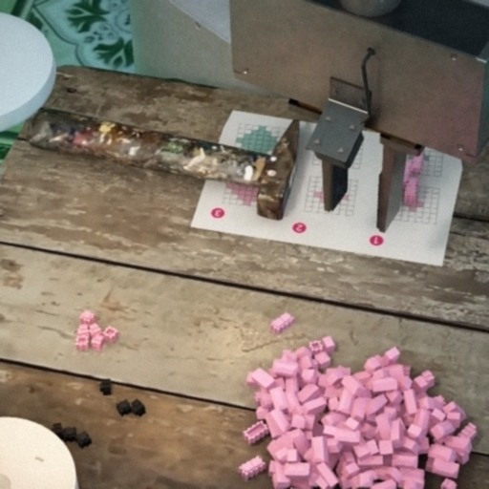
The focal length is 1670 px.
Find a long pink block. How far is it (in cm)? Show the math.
Pixel: (246, 470)
Edge pixels: (241, 473), (262, 462)
Span in the image = sqrt((262 - 241)**2 + (473 - 462)**2) = 24 px
Actual span ~ 1.5 cm
Depth = focal length * actual span / span in the image = 1670 * 1.5 / 24 = 104.4 cm
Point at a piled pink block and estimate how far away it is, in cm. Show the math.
Pixel: (282, 423)
Edge pixels: (272, 410), (286, 431)
Span in the image = sqrt((286 - 272)**2 + (431 - 410)**2) = 25 px
Actual span ~ 1.5 cm
Depth = focal length * actual span / span in the image = 1670 * 1.5 / 25 = 100.2 cm
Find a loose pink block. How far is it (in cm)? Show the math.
Pixel: (287, 319)
Edge pixels: (273, 329), (291, 317)
Span in the image = sqrt((291 - 273)**2 + (329 - 317)**2) = 22 px
Actual span ~ 1.5 cm
Depth = focal length * actual span / span in the image = 1670 * 1.5 / 22 = 113.9 cm
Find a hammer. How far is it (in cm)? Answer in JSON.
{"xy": [185, 159], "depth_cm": 117.9}
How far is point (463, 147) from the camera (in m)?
0.982
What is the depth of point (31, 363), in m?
1.088
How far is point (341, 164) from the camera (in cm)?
100.5
